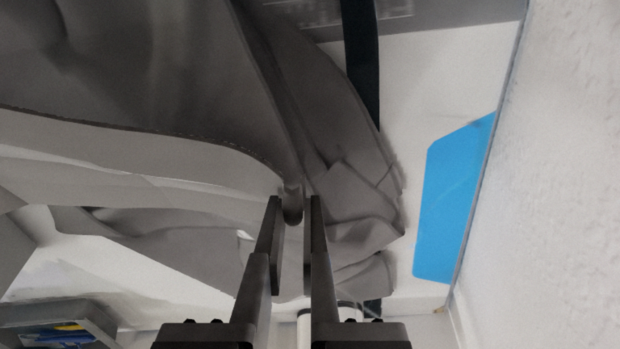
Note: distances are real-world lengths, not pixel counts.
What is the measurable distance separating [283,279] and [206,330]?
45.9cm

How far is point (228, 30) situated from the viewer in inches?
10.09

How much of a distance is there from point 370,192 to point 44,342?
0.63 meters

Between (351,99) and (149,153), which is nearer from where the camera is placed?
(149,153)

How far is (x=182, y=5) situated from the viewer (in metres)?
0.22

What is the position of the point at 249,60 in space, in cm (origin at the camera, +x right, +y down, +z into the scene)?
(-4.8, -8.9, 28.3)

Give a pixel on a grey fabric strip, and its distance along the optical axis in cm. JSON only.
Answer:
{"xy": [78, 164], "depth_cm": 25.1}

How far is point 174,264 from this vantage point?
1.725 feet

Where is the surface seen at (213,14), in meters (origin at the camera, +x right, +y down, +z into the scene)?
(-0.065, -0.107, 0.240)

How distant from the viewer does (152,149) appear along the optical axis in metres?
0.20

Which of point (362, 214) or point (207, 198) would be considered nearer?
point (207, 198)

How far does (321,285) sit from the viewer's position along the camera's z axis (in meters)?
0.12

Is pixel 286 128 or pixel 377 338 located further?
pixel 286 128

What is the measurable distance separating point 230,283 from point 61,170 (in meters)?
0.33

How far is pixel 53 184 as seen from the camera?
30.6cm

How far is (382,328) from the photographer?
0.334ft

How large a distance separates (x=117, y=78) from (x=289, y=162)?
0.16 meters

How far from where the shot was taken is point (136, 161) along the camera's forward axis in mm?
207
